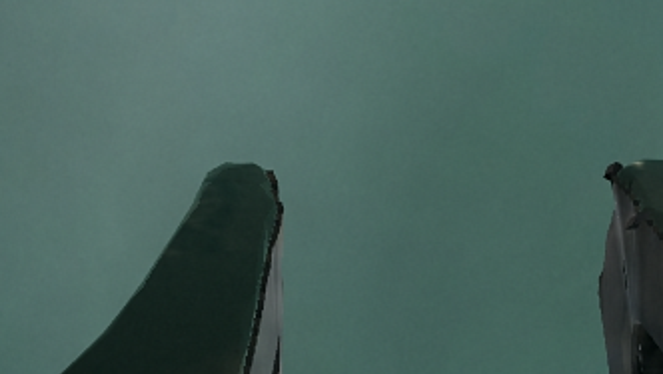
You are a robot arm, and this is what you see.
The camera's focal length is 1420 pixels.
(1) I need the actual distance from pixel [234, 59] to pixel [586, 53], not the on-screen one. No need to be exact.
Solution: 2 inches
(2) Could you check if pixel [344, 55] is closer to the camera than 20 inches?
Solution: yes
(3) How far are pixel [304, 225] and pixel [344, 55] from each other? No need to be exact.
Solution: 1 inch
(4) How far does pixel [234, 59] lie from the point of view of this shot? No need to be exact.
Solution: 7 inches
(5) What is the true 3D distance from pixel [476, 251] to pixel [456, 115]? No need to be exact.
Solution: 1 inch
(6) So how far away from us is pixel [416, 287] in this picture? No need to be exact.
Solution: 8 inches
